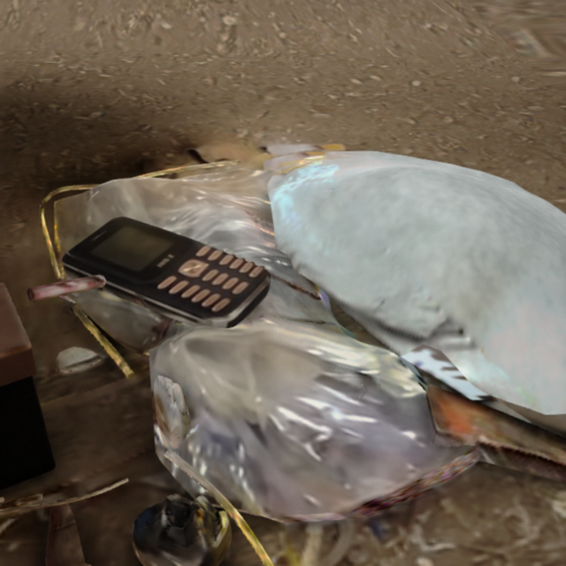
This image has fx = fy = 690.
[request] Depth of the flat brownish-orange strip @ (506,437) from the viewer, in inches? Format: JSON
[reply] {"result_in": 13.4}
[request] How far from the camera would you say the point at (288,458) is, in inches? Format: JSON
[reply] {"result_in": 12.3}
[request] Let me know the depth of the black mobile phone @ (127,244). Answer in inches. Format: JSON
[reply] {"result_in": 15.6}
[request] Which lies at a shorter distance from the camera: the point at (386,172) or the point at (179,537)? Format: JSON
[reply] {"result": "point at (179,537)"}
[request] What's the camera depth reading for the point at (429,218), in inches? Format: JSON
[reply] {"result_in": 13.5}
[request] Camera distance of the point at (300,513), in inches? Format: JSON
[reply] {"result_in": 12.1}
